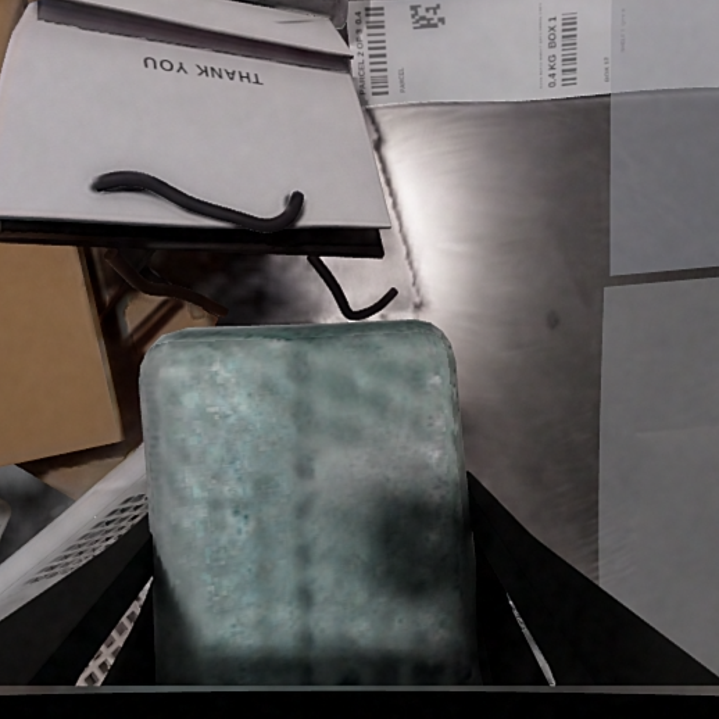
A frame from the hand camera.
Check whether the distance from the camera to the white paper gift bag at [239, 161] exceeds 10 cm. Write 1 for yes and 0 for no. 1
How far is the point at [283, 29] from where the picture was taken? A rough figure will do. 27 cm
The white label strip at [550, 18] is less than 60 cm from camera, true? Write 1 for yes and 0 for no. 1
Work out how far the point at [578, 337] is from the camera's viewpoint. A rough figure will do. 34 cm
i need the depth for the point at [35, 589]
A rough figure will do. 30 cm
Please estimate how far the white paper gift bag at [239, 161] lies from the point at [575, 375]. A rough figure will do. 27 cm
